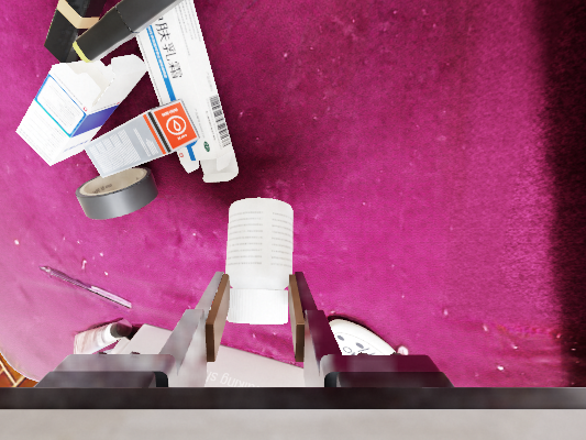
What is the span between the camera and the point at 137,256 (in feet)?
1.074

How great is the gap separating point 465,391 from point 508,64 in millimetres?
176

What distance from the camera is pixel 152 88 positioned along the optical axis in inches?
8.94

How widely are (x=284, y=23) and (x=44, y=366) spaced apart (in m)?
0.672

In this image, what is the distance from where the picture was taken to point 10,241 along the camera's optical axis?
36.9 cm

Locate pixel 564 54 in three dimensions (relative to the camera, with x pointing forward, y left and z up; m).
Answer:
(0.168, -0.131, 0.080)

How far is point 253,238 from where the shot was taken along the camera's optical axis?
150 mm

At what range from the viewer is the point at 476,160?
0.665ft

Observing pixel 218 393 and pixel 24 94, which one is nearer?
pixel 218 393

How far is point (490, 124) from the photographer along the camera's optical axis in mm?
191

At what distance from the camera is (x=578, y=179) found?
0.643 feet

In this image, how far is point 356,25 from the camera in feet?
0.592

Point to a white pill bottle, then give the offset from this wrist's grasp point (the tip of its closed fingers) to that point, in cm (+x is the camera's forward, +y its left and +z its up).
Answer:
(267, 259), offset (-0.8, -0.5, 1.5)

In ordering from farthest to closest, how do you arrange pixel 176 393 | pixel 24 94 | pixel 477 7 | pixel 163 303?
pixel 163 303
pixel 24 94
pixel 477 7
pixel 176 393

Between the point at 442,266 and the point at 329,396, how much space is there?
213 mm

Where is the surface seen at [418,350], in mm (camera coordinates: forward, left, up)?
(296, -109, -115)

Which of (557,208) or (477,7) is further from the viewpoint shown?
(557,208)

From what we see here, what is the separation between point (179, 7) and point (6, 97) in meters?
0.194
